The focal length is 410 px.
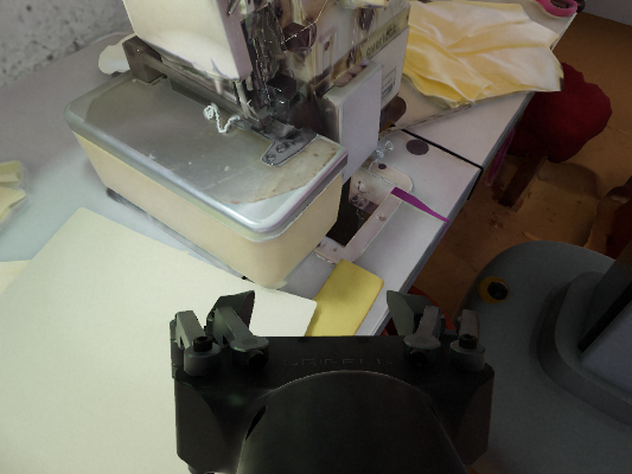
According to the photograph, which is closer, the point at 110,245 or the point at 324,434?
the point at 324,434

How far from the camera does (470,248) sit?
47.95 inches

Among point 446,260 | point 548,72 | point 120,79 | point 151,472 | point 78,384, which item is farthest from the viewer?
point 446,260

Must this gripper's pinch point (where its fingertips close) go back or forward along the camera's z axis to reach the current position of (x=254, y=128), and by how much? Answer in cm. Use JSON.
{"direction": "forward", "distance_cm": 8.8}

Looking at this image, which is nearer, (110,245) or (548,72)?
(110,245)

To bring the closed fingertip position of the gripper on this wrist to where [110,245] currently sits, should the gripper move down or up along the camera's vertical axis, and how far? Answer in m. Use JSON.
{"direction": "up", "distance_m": 0.025}

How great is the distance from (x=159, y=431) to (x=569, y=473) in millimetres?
692

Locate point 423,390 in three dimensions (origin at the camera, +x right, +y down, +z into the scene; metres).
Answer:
(0.028, 0.040, 0.105)

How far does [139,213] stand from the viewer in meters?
0.415

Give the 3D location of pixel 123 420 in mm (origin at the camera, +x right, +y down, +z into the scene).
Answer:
(-128, 122, 278)

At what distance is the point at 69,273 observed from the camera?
345 mm

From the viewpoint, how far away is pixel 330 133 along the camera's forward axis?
1.201ft

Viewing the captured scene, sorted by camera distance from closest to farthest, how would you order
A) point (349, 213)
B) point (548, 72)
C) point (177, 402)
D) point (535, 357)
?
point (177, 402)
point (548, 72)
point (535, 357)
point (349, 213)

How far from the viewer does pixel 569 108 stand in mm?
1300

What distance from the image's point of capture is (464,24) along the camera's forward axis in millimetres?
589

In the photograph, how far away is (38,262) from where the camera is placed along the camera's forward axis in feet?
1.152

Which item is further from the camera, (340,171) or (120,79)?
(120,79)

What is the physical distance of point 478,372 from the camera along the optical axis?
4.57 inches

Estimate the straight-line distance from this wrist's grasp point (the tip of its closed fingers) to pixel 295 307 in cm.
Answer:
9.8

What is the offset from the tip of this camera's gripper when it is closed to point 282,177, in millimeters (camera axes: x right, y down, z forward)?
(-27, -75, 58)

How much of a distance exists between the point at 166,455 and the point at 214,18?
0.899 feet

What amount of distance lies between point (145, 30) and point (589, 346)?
0.740 meters

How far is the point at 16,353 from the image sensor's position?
305 mm

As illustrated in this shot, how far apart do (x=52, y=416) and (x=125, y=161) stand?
184 mm

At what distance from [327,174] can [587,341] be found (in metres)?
0.612

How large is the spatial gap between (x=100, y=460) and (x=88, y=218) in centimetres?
20.8

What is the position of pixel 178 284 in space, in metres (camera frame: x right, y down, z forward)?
(-0.112, 0.039, 0.338)
